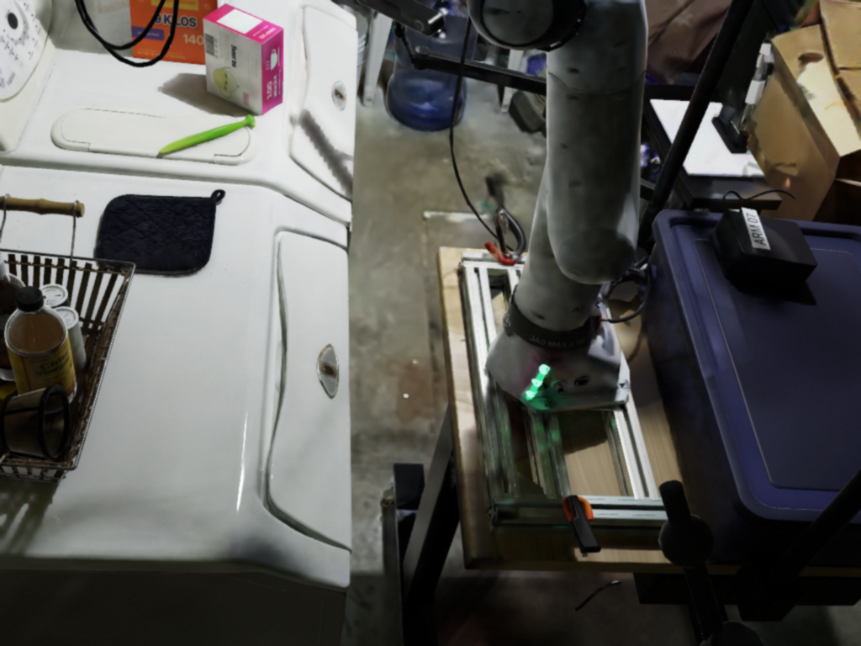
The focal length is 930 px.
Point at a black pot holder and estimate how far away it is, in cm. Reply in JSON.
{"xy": [188, 224], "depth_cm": 143.6}
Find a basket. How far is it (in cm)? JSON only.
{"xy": [45, 205], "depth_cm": 124.0}
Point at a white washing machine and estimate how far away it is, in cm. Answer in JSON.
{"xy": [329, 106], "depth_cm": 179.4}
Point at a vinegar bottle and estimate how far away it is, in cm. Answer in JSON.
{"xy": [35, 347], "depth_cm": 108.6}
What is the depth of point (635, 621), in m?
2.12
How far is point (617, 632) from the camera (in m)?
2.10
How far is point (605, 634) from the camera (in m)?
2.09
